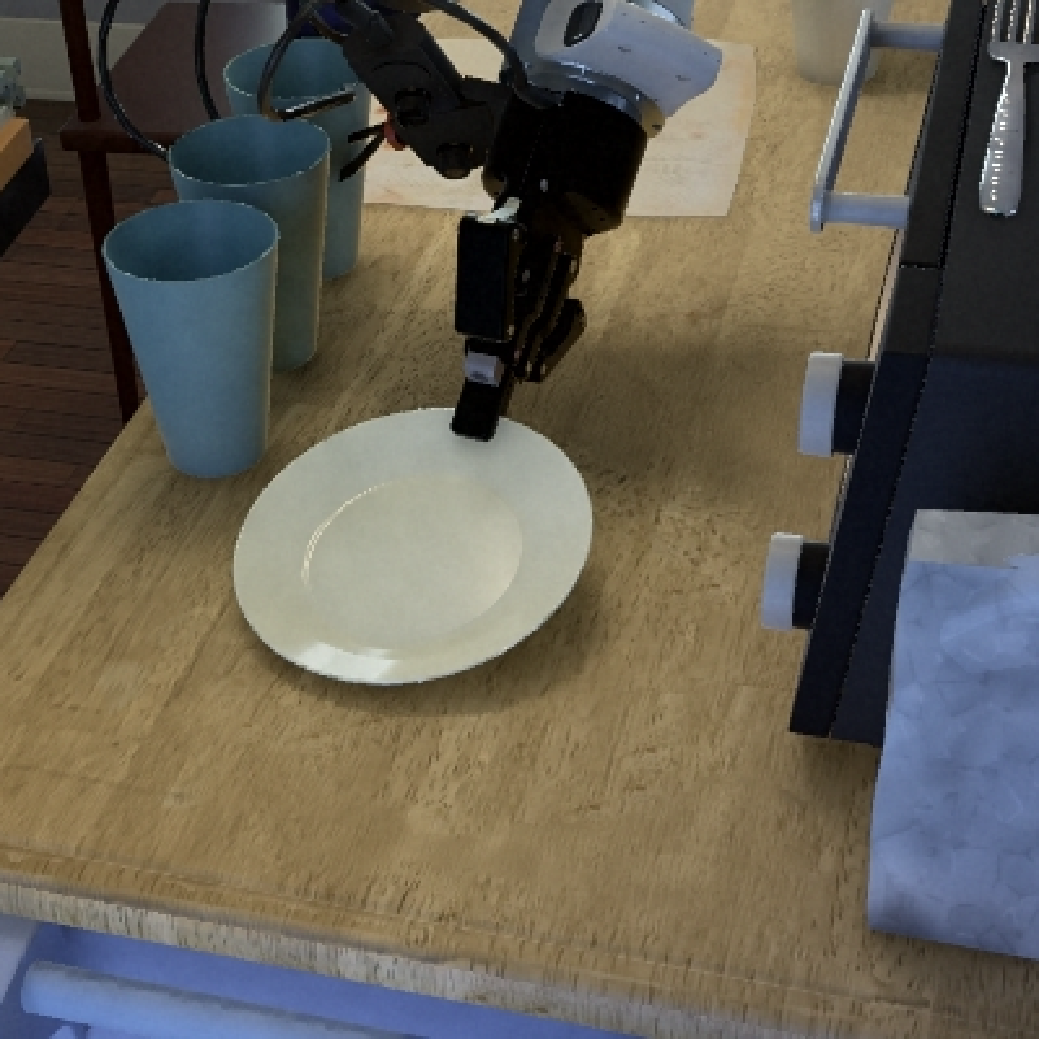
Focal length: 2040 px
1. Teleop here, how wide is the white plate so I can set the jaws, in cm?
About 17.0 cm
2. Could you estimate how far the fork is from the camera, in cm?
About 84.4 cm
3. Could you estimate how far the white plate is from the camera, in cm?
About 98.4 cm
